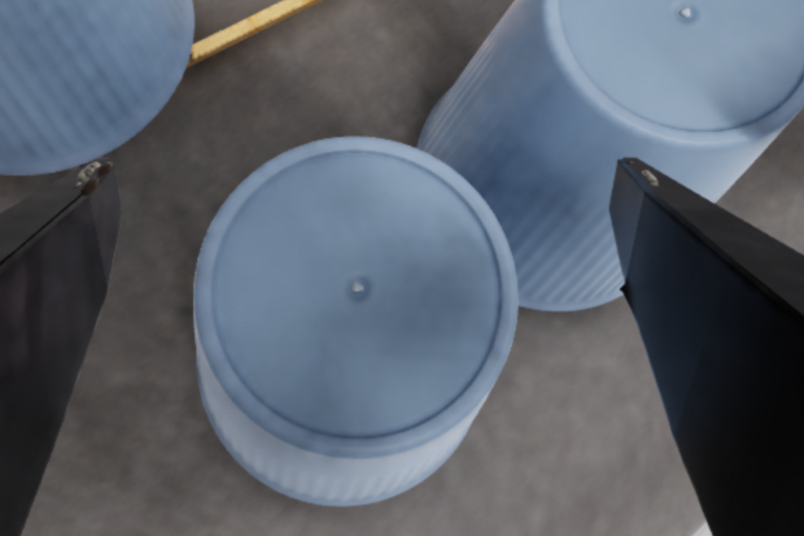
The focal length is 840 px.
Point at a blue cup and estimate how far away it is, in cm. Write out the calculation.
Pixel: (345, 370)
Endpoints: (193, 321), (516, 321)
Apparent size = 516 − 193 = 323 px
Actual size ≈ 5.5 cm
Distance = focal length × actual size / apparent size = 840 × 5.5 / 323 = 14.3 cm
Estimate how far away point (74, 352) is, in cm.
11.3
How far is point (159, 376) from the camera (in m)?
0.244
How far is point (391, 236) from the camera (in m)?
0.149
